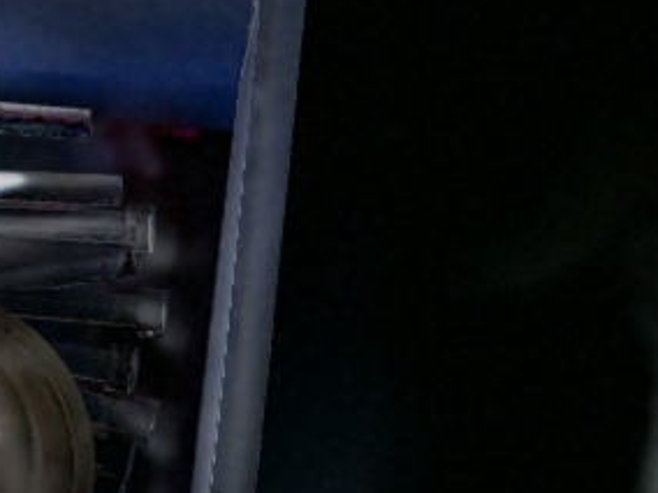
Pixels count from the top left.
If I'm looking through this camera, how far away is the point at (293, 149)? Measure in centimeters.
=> Its depth is about 30 cm.
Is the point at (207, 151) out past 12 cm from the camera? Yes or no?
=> yes
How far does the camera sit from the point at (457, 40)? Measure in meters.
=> The depth is 0.30 m.
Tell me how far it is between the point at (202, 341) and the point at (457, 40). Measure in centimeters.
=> 9 cm
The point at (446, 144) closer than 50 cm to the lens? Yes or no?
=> yes
